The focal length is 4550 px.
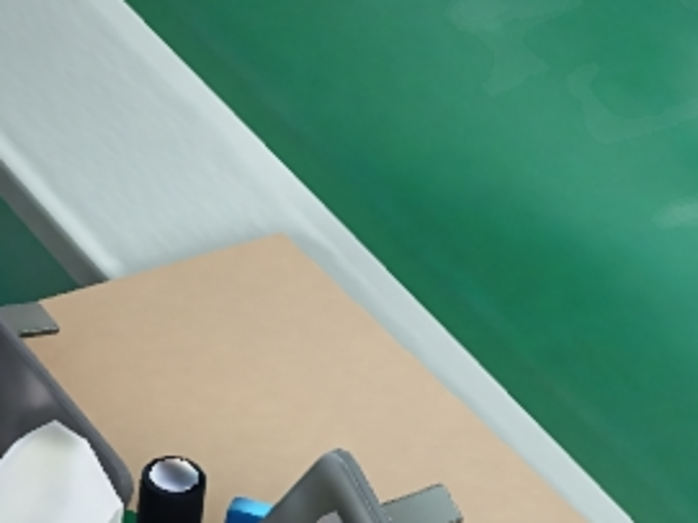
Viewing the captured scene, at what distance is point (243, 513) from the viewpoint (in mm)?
634

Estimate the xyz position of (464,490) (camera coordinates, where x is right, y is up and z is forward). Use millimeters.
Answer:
(17, -34, 665)

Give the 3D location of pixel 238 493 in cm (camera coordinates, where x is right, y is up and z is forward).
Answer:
(-1.6, -3.4, 66.1)

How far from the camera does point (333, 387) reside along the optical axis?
2.243 feet

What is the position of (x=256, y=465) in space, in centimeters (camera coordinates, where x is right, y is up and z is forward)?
(-1.4, -3.0, 66.7)

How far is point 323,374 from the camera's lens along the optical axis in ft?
2.252

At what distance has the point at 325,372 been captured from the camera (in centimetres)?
68.7

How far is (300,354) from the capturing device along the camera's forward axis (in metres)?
0.690

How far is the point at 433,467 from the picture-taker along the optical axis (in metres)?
0.669

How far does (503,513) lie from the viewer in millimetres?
661

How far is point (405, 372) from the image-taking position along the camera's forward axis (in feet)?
2.258

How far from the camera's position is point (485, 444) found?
0.674 metres
